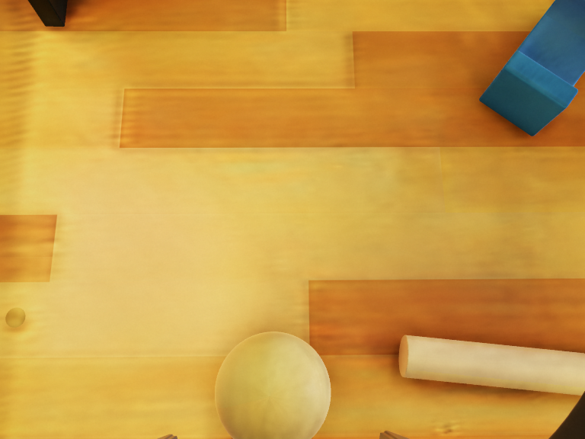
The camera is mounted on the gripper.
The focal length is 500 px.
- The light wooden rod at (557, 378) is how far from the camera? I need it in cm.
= 18.4
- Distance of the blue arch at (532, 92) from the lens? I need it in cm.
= 20.2
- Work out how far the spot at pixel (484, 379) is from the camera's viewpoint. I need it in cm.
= 18.5
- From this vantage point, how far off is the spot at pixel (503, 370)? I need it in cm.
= 18.4
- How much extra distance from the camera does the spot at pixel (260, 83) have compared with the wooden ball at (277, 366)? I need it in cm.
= 6.9
